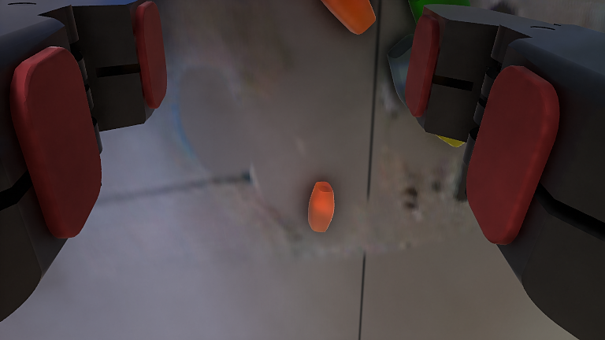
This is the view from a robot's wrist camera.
Question: I want to know how far the orange toy located at (317, 218) is from the camera.
Answer: Estimated at 238 millimetres.

Question: Estimate depth: the spot at (515, 50).
Answer: 84 millimetres, roughly.

Question: The spot at (116, 79) closer than the spot at (565, 246)?
Answer: No

Question: Range to the spot at (593, 79)?
Answer: About 62 millimetres.

Question: Give me the depth of the spot at (495, 136).
Answer: Roughly 85 millimetres from the viewpoint.

Question: Find the depth of the spot at (510, 215).
Answer: Around 75 millimetres.

Question: Say whether the spot at (125, 10) is located less than 170 millimetres from the camera that shot this.
Answer: Yes

